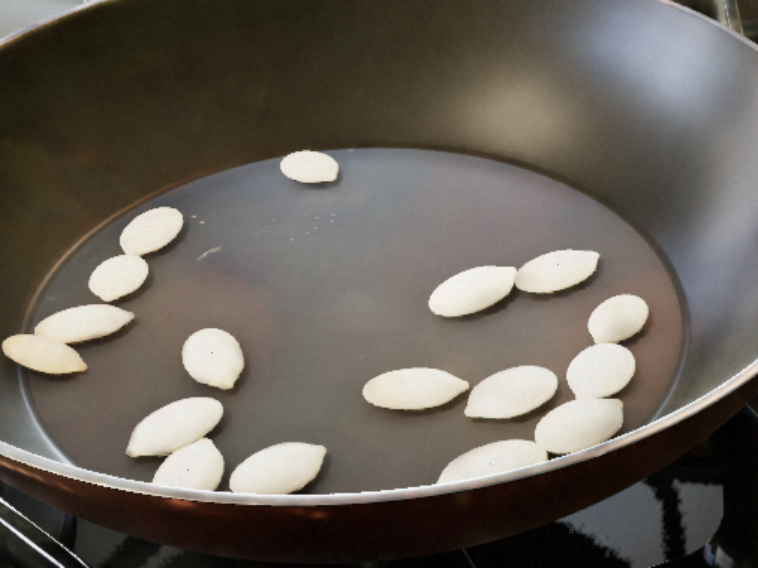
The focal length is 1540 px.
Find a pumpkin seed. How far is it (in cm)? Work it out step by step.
Position in the image: (406, 391)
Edges: (364, 389), (468, 389)
Apparent size = 468 - 364 = 104 px
Real size ~ 2.1 cm
Depth = focal length * real size / apparent size = 1540 * 2.1 / 104 = 31.1 cm
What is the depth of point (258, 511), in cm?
23.0
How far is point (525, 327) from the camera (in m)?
0.325
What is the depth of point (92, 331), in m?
0.324
